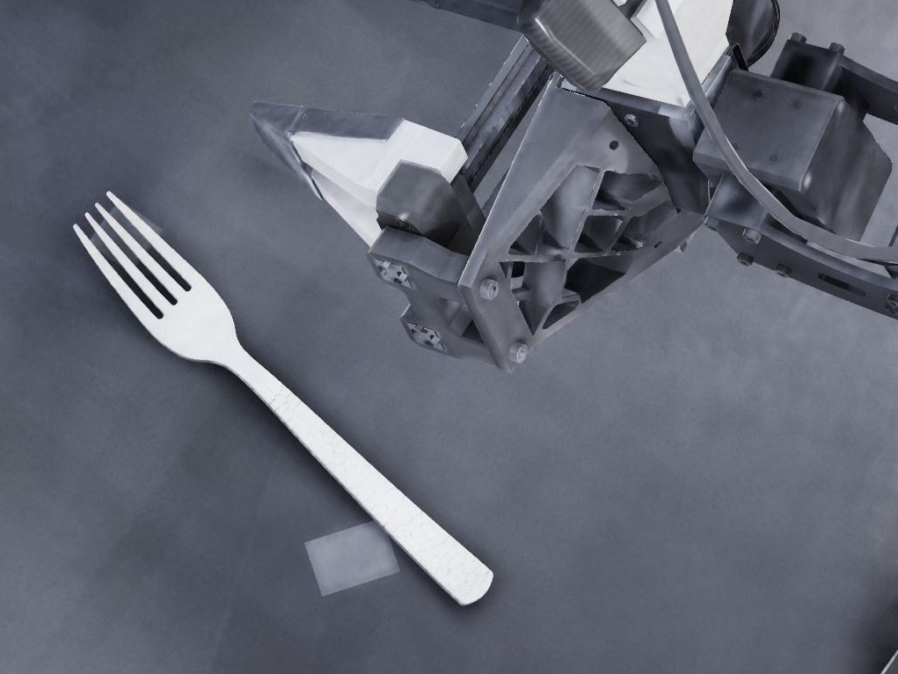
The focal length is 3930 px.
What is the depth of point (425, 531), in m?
1.326
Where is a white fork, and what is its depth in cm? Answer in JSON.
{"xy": [192, 331], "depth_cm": 134.0}
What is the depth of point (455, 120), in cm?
136.4
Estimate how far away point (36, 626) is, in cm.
131.8
